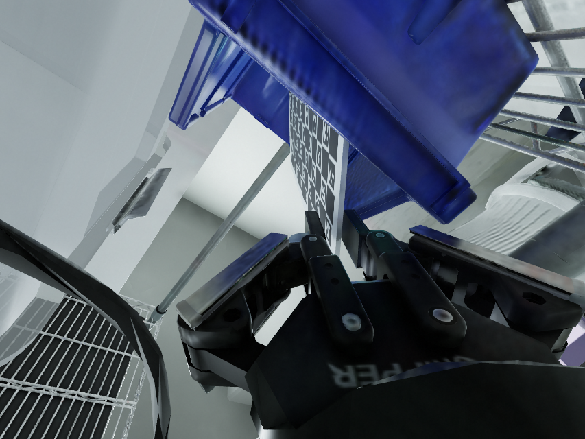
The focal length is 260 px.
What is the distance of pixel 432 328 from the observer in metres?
0.071

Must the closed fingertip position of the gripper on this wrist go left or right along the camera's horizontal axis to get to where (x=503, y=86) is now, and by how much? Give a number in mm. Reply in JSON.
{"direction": "right", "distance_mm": 69}

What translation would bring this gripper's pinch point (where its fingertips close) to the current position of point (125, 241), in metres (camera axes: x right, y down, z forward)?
(-0.929, 0.118, 1.206)

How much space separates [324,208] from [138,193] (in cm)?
20.2

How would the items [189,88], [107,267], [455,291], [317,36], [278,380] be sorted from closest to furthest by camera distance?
1. [278,380]
2. [317,36]
3. [455,291]
4. [189,88]
5. [107,267]

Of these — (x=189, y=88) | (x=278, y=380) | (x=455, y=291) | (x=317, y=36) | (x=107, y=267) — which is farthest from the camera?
(x=107, y=267)

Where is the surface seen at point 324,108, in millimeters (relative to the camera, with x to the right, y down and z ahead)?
(11, -41, 98)

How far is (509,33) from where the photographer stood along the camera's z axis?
11.0cm

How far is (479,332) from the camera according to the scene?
0.078 m

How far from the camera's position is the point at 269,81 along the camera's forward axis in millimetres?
394

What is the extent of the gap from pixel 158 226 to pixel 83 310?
73.8 cm

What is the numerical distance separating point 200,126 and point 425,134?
1194mm

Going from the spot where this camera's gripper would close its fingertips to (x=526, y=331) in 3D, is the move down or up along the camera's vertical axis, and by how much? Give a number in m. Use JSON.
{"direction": "down", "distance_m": 0.032}

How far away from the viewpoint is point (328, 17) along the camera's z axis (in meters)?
0.095

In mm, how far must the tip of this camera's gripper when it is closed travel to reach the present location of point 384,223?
1997

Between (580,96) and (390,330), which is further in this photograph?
(580,96)

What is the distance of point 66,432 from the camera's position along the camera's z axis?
502 mm

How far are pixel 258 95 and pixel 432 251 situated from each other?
1.212 feet

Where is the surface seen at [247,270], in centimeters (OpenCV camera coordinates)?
(-1.7, 1.9, 9.7)

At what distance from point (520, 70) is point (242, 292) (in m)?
0.149

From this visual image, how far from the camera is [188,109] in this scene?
148mm

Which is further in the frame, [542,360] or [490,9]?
[490,9]

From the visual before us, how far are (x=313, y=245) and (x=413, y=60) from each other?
3.39 inches

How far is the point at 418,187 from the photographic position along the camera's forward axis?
11.7 cm

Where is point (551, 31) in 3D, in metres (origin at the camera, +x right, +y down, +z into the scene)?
(0.101, -0.074, 0.107)

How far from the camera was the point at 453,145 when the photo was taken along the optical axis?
12.4 centimetres
